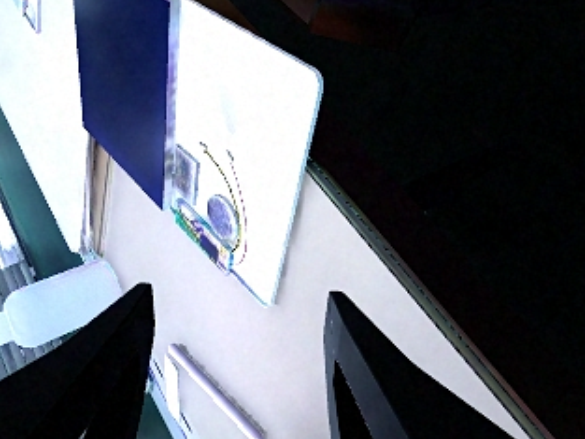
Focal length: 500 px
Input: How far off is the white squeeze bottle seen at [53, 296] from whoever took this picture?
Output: 48 cm
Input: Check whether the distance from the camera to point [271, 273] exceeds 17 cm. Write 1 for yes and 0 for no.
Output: 1
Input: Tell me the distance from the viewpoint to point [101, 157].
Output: 45 cm
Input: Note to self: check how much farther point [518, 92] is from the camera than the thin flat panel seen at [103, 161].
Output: 46 cm
